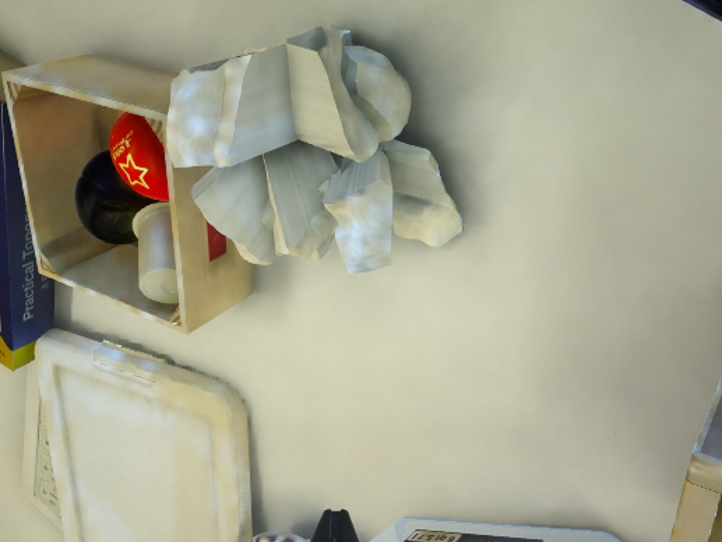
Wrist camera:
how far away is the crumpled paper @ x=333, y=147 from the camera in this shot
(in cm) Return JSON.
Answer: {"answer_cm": 33.6}
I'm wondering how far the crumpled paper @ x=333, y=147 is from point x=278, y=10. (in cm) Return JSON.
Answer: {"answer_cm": 11.2}
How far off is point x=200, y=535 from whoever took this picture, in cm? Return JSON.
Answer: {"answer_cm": 60.5}
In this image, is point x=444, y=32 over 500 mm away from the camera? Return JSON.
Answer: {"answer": false}
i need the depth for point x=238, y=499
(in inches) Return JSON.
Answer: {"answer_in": 22.2}
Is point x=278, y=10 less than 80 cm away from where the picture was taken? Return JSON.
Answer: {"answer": true}
